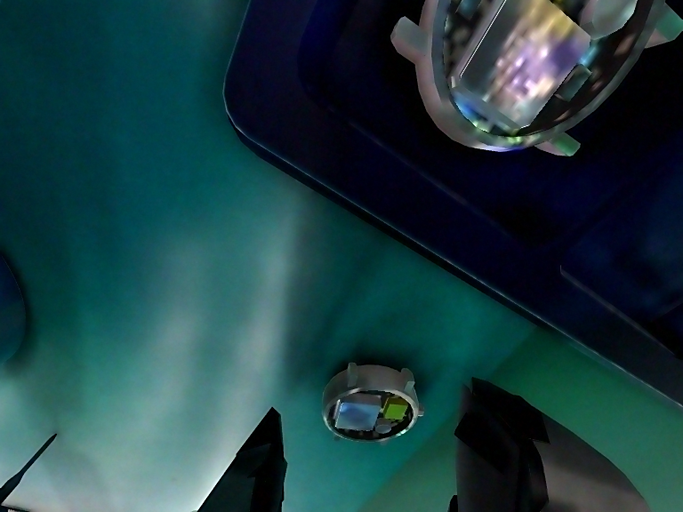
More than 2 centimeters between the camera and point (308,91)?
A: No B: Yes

B

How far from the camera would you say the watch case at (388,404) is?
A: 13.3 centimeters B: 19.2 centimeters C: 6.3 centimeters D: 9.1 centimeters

D

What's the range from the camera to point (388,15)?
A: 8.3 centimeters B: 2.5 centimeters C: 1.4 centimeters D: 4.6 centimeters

D

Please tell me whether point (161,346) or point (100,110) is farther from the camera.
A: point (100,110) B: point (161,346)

B

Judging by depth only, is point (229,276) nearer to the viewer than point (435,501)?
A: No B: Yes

B

